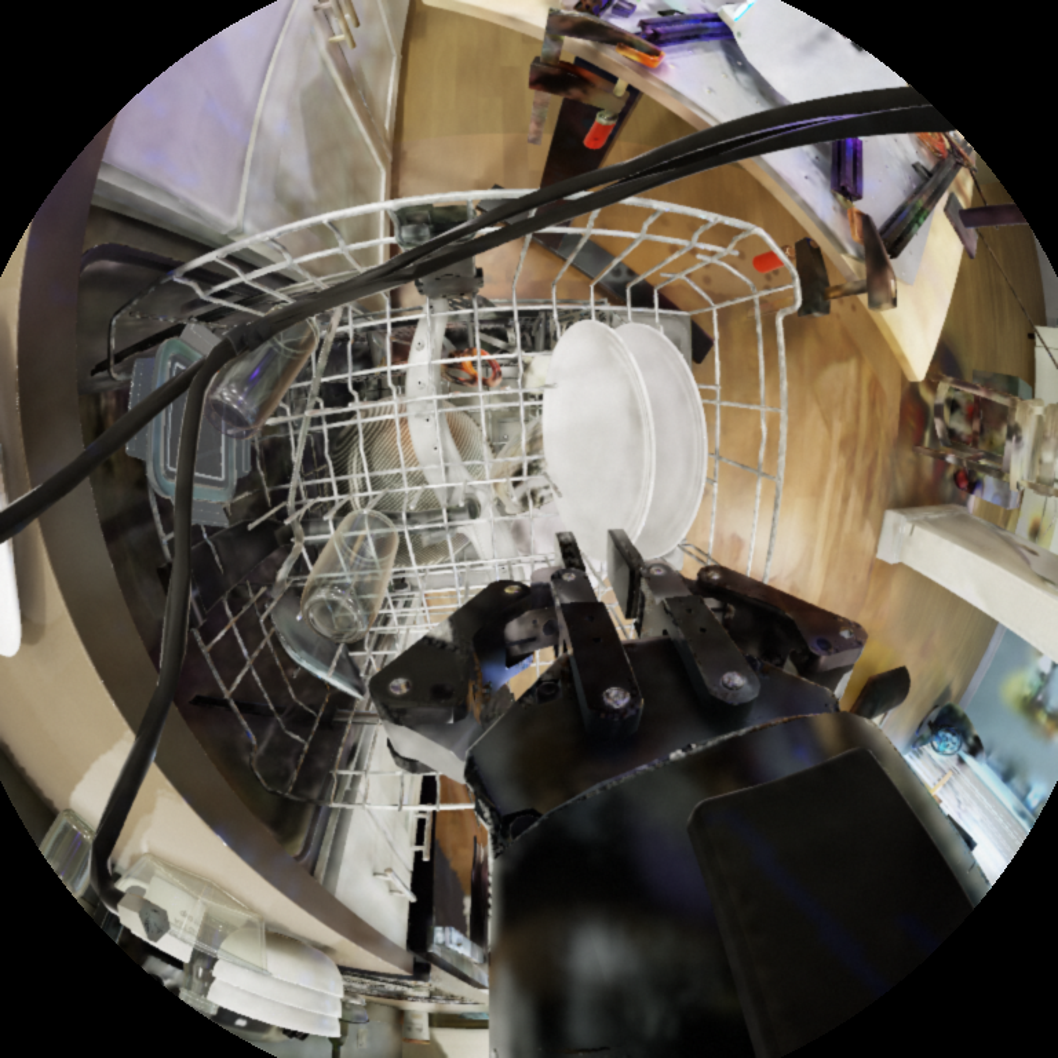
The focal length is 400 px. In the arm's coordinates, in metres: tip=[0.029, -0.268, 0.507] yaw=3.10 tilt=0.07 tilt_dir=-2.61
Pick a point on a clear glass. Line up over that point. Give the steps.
Clear glass: pixel (329, 605)
Where the gripper would land: (517, 435)
Gap right in the image ≈ -0.173 m
Gap up in the image ≈ -0.074 m
Image right, in the arm's axes = (cos(yaw), sin(yaw)) = (cos(3.10), sin(3.10)) = (-0.999, 0.042)
Image up, in the arm's axes = (-sin(yaw), cos(yaw)) = (-0.042, -0.999)
Move = gap right * image right + gap up * image up = -0.173 * (-0.999, 0.042) + (-0.074) * (-0.042, -0.999) = (0.176, 0.067) m
Target = tip + move = (0.029, -0.268) + (0.176, 0.067) = (0.205, -0.201) m
Length of the move = sqrt(0.176^2 + 0.067^2) = 0.188 m
Lined up to begin with (within 0.02 m)? 0.188 >= 0.02, so no
